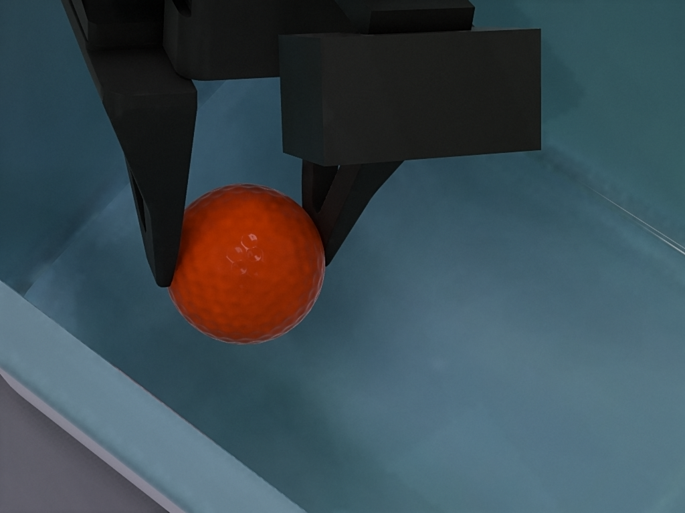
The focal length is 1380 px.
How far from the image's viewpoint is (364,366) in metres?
0.48

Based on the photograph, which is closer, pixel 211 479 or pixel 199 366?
pixel 211 479

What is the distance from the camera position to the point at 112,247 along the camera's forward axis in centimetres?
49.7

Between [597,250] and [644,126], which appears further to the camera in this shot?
[597,250]

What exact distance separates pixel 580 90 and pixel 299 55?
24.5 cm

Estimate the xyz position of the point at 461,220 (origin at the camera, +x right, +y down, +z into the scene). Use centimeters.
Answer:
(4.3, -1.3, 50.3)

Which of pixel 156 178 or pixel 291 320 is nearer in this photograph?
pixel 156 178

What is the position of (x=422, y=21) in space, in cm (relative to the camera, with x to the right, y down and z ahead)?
(1.4, -4.2, 24.6)

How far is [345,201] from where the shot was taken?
356 millimetres

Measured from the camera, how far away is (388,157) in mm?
243

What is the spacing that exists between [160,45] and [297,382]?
0.18 metres

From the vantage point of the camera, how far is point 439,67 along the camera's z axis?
9.57 inches

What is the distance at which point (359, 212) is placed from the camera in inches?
14.25

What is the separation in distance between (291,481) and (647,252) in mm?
153

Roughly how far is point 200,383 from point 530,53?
25.4 centimetres

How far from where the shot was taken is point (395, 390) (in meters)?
0.47

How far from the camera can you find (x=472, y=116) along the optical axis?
0.25 metres
